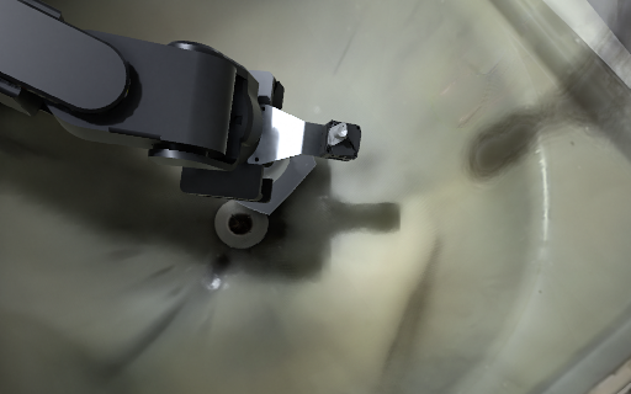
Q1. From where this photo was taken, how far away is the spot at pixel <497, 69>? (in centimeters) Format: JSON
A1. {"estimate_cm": 49.4}

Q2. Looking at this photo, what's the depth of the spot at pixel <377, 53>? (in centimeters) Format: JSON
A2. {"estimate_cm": 57.2}

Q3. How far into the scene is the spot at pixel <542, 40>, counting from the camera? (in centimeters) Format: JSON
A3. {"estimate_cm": 46.3}

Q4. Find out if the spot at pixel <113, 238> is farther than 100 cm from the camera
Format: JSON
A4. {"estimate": false}

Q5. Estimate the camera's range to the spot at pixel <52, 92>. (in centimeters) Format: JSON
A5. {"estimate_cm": 31.5}

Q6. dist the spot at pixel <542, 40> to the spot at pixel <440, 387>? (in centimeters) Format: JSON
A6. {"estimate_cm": 28.2}

